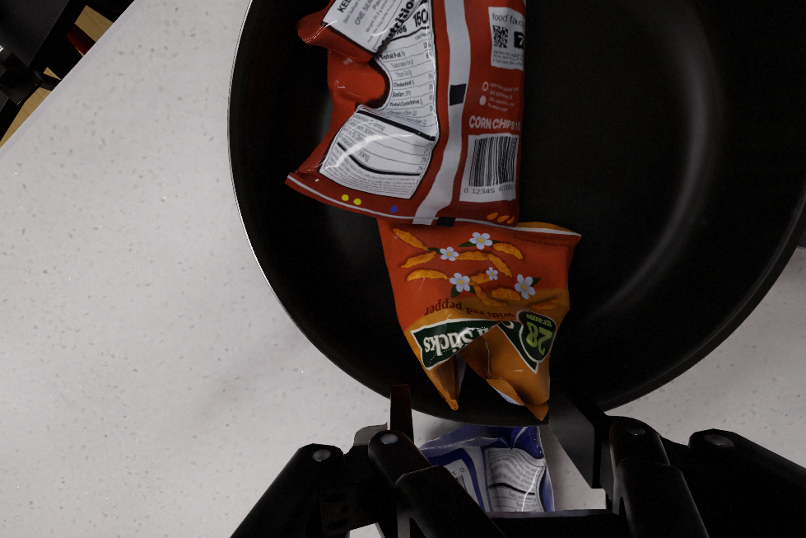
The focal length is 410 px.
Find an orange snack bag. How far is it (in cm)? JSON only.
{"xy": [509, 331], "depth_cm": 19.8}
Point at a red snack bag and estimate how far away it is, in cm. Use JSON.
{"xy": [454, 58], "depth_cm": 18.1}
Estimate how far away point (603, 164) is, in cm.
24.6
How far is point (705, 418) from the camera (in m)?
0.288
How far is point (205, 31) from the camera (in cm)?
23.2
